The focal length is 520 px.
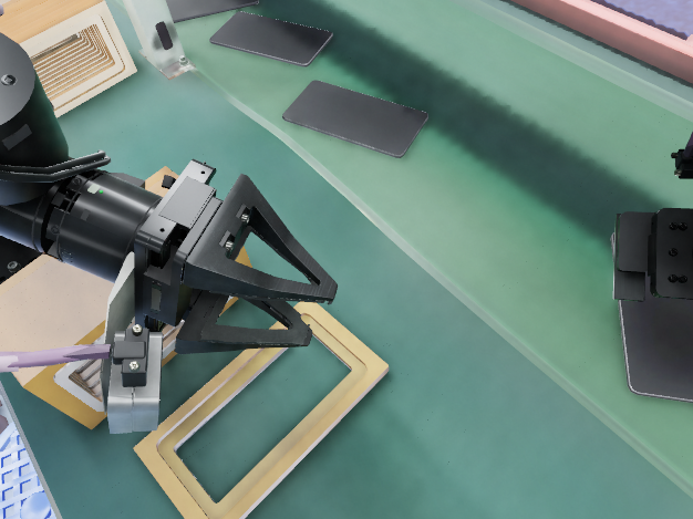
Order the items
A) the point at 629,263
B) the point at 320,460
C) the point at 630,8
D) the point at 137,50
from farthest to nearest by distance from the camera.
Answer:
the point at 137,50, the point at 630,8, the point at 320,460, the point at 629,263

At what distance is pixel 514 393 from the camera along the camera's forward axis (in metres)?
0.456

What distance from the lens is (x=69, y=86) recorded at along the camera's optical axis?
711mm

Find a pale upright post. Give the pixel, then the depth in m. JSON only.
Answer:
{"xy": [151, 20], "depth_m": 0.697}

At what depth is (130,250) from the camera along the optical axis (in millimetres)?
275

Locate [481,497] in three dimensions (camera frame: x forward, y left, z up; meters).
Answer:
(0.412, -0.105, -0.186)

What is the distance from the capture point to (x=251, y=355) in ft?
1.567

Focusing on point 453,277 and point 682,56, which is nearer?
point 453,277

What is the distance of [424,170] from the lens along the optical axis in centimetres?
61.3

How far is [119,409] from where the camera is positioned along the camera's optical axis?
239 millimetres

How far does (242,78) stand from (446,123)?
29.6cm

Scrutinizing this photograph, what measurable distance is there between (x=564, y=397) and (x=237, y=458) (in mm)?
283

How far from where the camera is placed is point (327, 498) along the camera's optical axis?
41.8 centimetres

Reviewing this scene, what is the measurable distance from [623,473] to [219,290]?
0.354m

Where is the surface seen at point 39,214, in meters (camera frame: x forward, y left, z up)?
(0.271, 0.161, 0.024)

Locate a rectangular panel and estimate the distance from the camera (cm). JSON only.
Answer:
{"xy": [363, 113], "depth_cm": 66.9}

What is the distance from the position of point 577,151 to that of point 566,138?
0.022m

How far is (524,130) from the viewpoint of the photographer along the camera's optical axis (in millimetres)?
640
